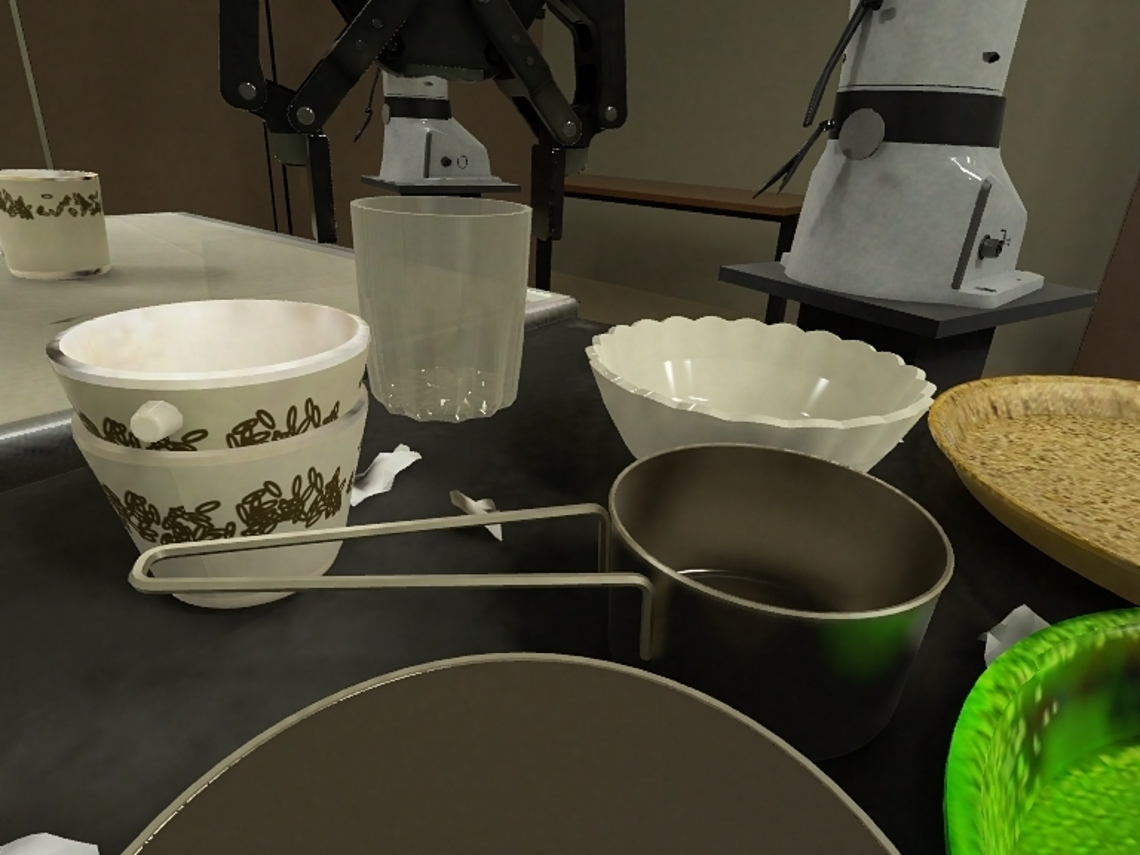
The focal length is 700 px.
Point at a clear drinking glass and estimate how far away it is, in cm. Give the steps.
Pixel: (466, 327)
Edges: (359, 309), (525, 309)
Span in the image = 525 - 359 = 166 px
Actual span: about 6.7 cm
Distance from the camera = focal length * actual span / span in the image = 700 * 6.7 / 166 = 28.3 cm
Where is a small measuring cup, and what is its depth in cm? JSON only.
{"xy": [738, 546], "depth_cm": 19.8}
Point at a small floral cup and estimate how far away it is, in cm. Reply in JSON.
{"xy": [171, 349], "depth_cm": 18.8}
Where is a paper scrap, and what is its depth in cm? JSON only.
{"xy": [370, 481], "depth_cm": 23.5}
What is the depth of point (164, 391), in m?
0.137
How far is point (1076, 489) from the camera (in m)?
0.258
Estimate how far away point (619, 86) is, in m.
0.282
